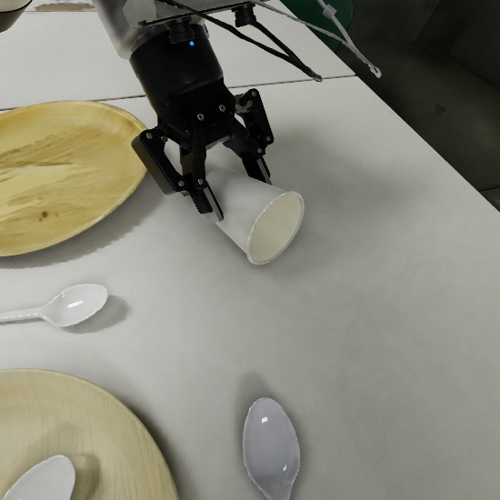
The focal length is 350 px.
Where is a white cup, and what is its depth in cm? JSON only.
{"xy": [258, 233], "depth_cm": 37.0}
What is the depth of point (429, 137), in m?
1.20
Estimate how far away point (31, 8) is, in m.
0.79
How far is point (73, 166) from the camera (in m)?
0.43
